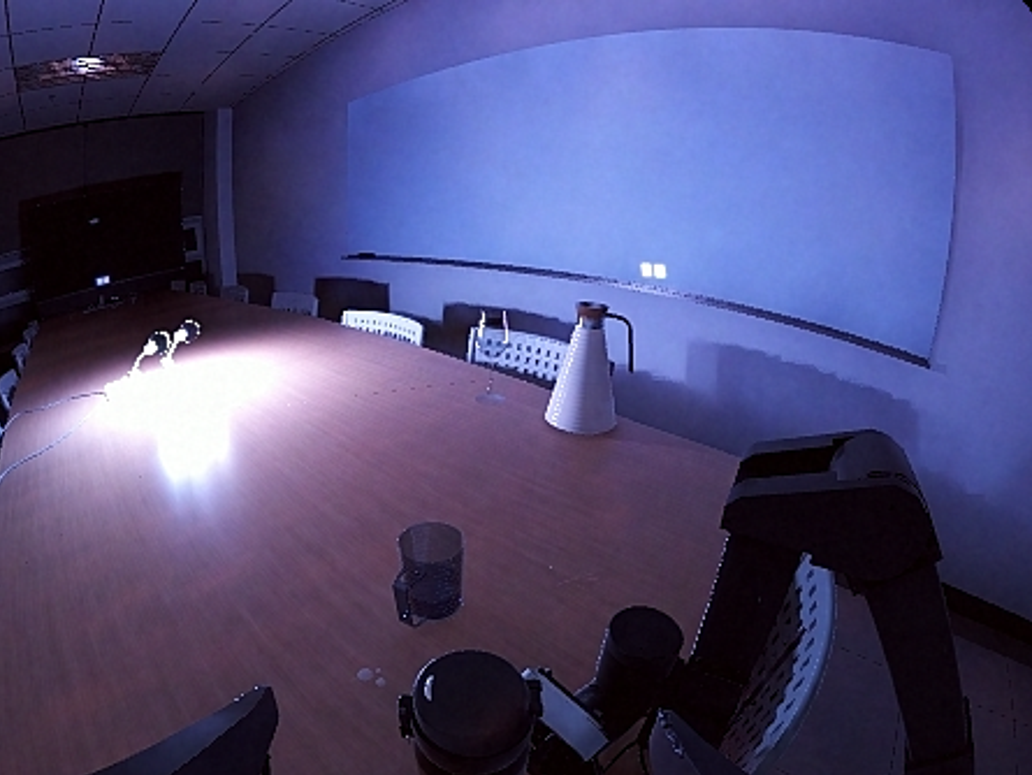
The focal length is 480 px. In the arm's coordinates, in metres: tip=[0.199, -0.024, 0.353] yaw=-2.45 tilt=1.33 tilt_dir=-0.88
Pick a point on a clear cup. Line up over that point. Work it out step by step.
Clear cup: at (434, 592)
Where the gripper would land: below the picture
Gap right in the picture ≈ -0.057 m
Gap up in the picture ≈ 0.331 m
Picture right, in the arm's axes = (cos(yaw), sin(yaw)) = (cos(-2.45), sin(-2.45)) = (-0.770, -0.638)
Picture up, in the arm's axes = (-sin(yaw), cos(yaw)) = (0.638, -0.770)
Move = gap right · picture right + gap up · picture up = -0.057 · (-0.770, -0.638) + 0.331 · (0.638, -0.770) = (0.255, -0.219) m
New position = tip + move = (0.199, -0.024) + (0.255, -0.219) = (0.454, -0.243) m
Length of the move = √(0.255² + (-0.219)²) = 0.336 m
Already lined up (within 0.02 m)? 0.336 ≥ 0.02, so no
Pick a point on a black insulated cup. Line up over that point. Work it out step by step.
Black insulated cup: at (476, 713)
Where the gripper would land: below the picture
Gap right in the picture ≈ 0.001 m
Gap up in the picture ≈ 0.069 m
Picture right, in the arm's axes = (cos(yaw), sin(yaw)) = (cos(-2.45), sin(-2.45)) = (-0.770, -0.638)
Picture up, in the arm's axes = (-sin(yaw), cos(yaw)) = (0.638, -0.770)
Move = gap right · picture right + gap up · picture up = 0.001 · (-0.770, -0.638) + 0.069 · (0.638, -0.770) = (0.043, -0.054) m
New position = tip + move = (0.199, -0.024) + (0.043, -0.054) = (0.242, -0.078) m
Length of the move = √(0.043² + (-0.054)²) = 0.069 m
Already lined up (within 0.02 m)? 0.069 ≥ 0.02, so no
